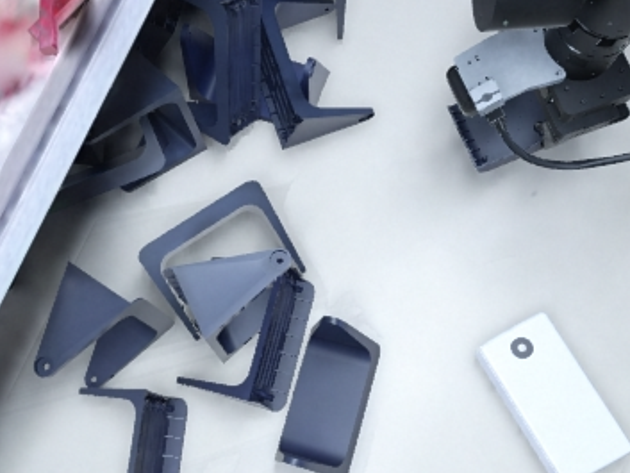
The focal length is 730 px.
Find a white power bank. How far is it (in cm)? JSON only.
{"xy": [518, 373], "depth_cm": 67.8}
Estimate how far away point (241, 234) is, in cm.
76.2
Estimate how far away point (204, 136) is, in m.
0.787
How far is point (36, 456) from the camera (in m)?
0.743
